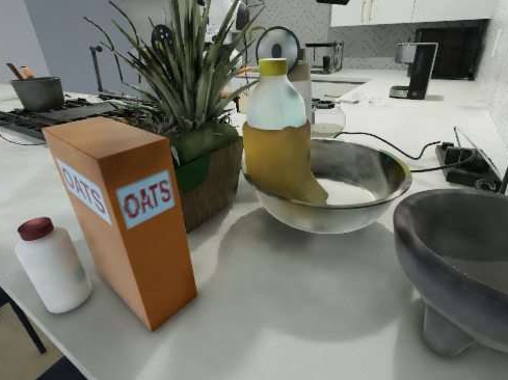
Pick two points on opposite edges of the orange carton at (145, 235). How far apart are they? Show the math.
Real size ≈ 24.8 cm
Edge pixels: (97, 116), (176, 313)
Size in the image = √((176 - 97)² + (313 - 116)²) = 212 px
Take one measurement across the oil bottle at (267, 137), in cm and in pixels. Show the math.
Real size ≈ 10.0 cm
Edge pixels: (243, 143), (310, 127)
Size in the image = √((310 - 243)² + (143 - 127)²) = 69 px
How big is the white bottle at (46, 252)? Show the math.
Real size ≈ 12.1 cm
Edge pixels: (30, 220), (74, 308)
Size in the image = √((74 - 30)² + (308 - 220)²) = 98 px
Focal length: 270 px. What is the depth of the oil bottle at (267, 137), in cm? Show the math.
Depth = focal length · real size / size in the image = 270 · 10.0 / 69 = 39.1 cm
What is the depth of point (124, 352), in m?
0.29
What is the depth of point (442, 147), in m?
0.70
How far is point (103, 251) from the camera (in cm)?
32.0
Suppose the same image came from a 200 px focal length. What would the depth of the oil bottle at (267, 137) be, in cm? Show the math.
Depth = focal length · real size / size in the image = 200 · 10.0 / 69 = 29.0 cm
